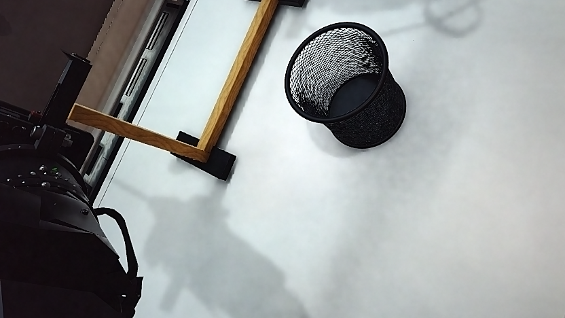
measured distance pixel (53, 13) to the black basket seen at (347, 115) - 0.51 m
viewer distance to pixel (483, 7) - 0.35 m
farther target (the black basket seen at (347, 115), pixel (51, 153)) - the black basket seen at (347, 115)
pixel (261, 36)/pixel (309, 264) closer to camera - pixel (309, 264)
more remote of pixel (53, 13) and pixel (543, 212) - pixel (53, 13)
